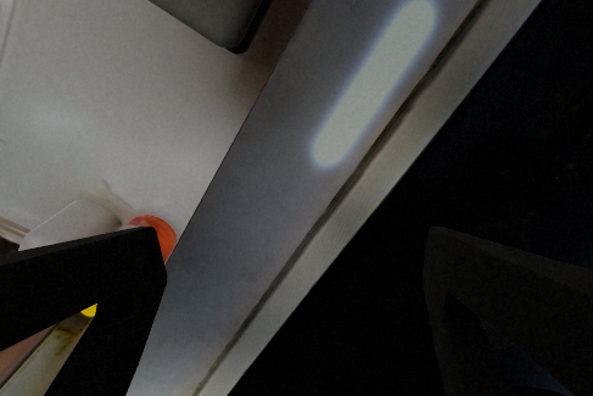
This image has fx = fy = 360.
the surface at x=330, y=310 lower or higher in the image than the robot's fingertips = lower
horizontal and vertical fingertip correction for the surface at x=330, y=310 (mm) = right: 8, down: 115
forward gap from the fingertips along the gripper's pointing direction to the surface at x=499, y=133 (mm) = 112
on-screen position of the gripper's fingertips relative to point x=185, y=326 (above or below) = above
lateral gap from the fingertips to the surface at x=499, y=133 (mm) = right: 93
